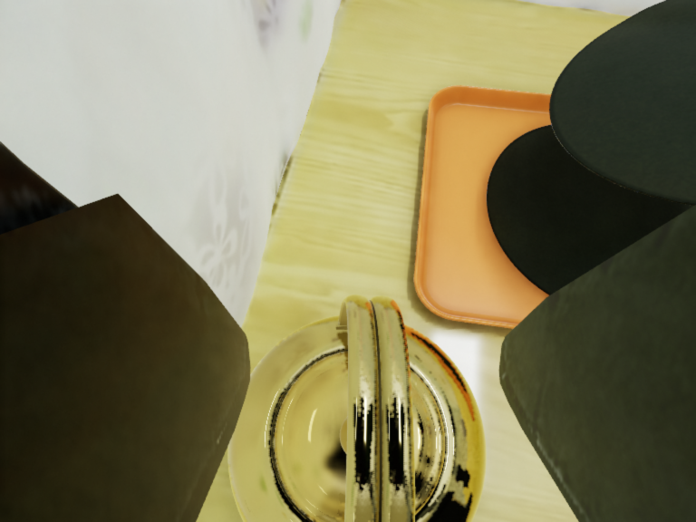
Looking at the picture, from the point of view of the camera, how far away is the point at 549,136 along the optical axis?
1.180ft

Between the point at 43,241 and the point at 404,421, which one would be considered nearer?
the point at 43,241

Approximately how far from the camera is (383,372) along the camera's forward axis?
0.378 feet

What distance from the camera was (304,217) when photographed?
1.091 feet

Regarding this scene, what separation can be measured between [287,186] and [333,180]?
39mm

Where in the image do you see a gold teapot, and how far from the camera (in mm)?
(249, 468), 182 mm

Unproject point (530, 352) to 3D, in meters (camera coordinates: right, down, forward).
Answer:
(0.032, 0.016, 0.074)

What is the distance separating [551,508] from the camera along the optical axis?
0.813 feet

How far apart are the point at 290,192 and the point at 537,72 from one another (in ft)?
0.871

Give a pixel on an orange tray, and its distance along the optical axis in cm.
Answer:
(474, 142), 36.0 cm

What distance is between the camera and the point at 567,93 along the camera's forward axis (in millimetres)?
255

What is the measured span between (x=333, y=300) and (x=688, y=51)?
0.261 m

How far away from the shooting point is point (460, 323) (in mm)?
295

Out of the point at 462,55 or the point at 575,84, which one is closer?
the point at 575,84

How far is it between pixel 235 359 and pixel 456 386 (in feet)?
0.478

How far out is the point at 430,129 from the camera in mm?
352

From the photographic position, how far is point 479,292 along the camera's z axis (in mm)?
302

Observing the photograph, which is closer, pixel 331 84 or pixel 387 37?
pixel 331 84

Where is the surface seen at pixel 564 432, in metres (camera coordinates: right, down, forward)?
(0.033, 0.026, 0.063)
